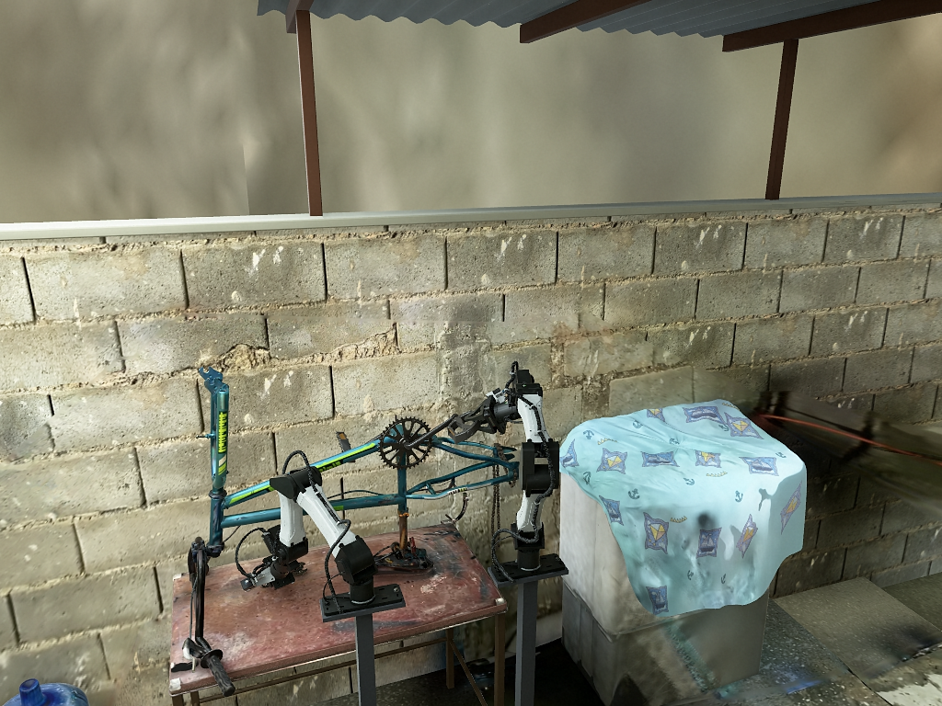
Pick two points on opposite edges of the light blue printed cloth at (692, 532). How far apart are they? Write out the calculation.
True size ≈ 76.6 cm
Edges: (673, 405), (704, 608)
Apparent size = √((704 − 673)² + (608 − 405)²) = 205 px
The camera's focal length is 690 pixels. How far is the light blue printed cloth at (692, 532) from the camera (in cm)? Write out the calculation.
Distance from the camera = focal length × true size / apparent size = 690 × 76.6 / 205 = 257.8 cm
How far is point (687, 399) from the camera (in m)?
2.886
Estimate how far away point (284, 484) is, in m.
1.843
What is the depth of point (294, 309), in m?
2.214
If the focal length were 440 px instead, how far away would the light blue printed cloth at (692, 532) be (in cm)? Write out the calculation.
Distance from the camera = focal length × true size / apparent size = 440 × 76.6 / 205 = 164.4 cm
